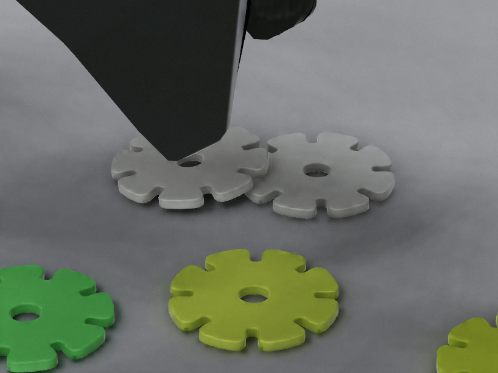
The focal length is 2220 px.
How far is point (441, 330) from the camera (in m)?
0.411
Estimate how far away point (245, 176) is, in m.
0.447
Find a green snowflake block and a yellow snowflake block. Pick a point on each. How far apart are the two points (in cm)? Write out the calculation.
Green snowflake block: at (78, 302), depth ≈ 41.0 cm
Yellow snowflake block: at (193, 309), depth ≈ 41.0 cm
Offset in the image plane ≈ 2.1 cm
Depth offset = 41.0 - 41.0 = 0.0 cm
Distance = sqrt(offset in the image plane^2 + depth offset^2) = sqrt(2.1^2 + 0.0^2) = 2.1 cm
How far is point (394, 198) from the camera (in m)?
0.452
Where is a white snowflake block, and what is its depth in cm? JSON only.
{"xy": [291, 190], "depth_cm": 44.8}
